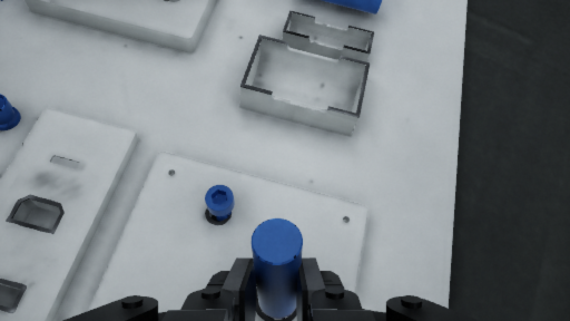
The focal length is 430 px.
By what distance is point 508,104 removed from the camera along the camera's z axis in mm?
274

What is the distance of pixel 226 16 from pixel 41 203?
157mm

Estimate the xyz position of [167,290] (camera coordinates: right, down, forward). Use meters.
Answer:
(-0.052, 0.057, 0.187)

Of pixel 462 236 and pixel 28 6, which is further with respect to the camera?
pixel 28 6

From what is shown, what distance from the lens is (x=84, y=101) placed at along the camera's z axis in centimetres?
23.7

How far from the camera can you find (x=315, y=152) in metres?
0.237

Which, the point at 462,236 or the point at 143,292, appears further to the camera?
the point at 462,236

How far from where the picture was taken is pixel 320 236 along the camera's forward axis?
0.205 m

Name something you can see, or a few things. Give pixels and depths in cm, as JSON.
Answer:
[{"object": "blue peg", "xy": [282, 264], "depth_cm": 12.7}, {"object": "small blue bolt", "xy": [217, 197], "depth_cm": 19.5}]

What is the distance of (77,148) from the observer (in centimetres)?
21.4

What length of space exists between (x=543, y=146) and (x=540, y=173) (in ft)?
0.066

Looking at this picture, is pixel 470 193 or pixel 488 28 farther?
pixel 488 28

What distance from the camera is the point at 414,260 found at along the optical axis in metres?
0.214

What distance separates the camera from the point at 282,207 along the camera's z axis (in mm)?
210

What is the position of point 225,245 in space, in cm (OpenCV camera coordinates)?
(-2.8, 4.0, 19.9)

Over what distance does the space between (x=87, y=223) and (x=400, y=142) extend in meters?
0.170

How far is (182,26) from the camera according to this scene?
0.825 ft

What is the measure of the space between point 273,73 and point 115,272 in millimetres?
140
